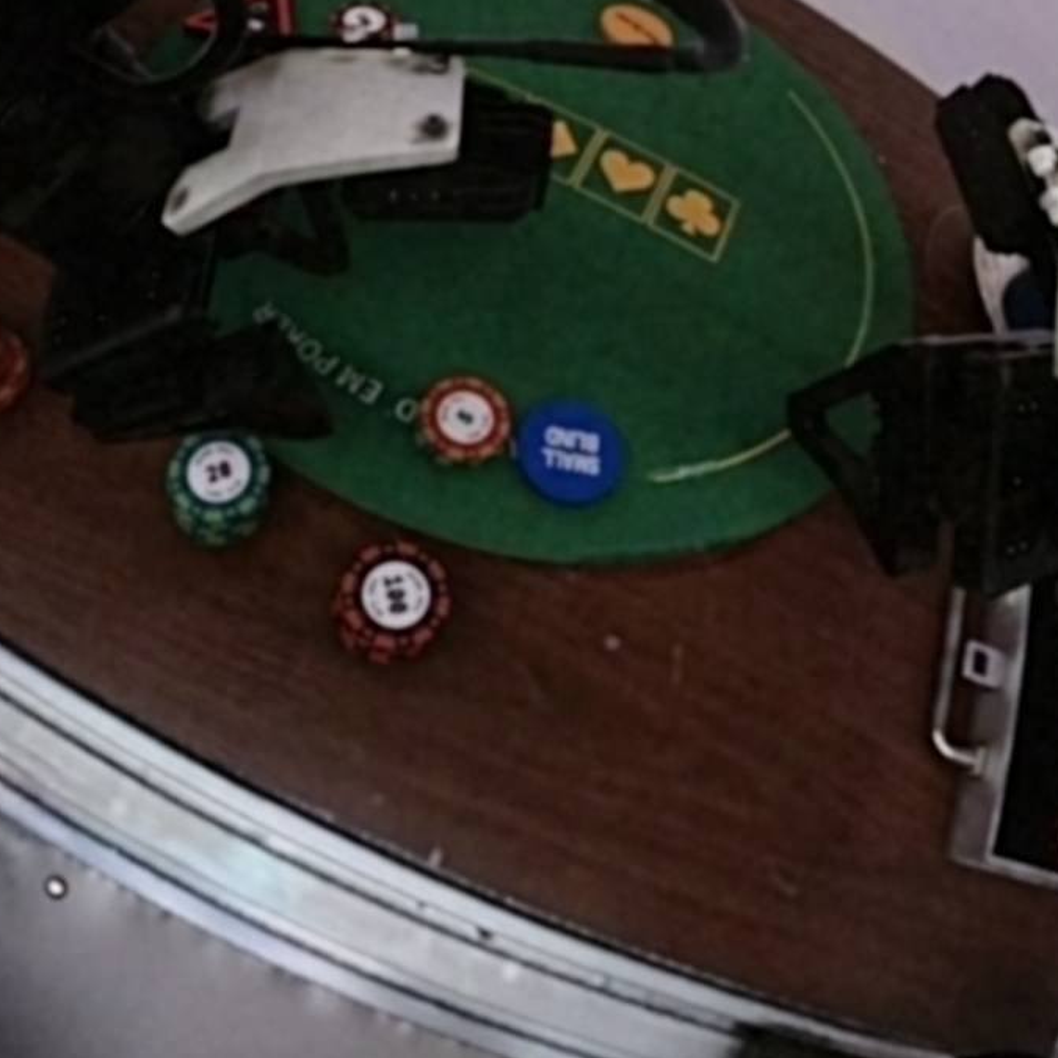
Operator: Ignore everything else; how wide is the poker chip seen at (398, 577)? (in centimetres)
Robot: about 4.0 centimetres
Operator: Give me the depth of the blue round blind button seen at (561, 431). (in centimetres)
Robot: about 35.2 centimetres
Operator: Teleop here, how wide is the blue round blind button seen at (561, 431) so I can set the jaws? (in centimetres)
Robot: about 4.9 centimetres
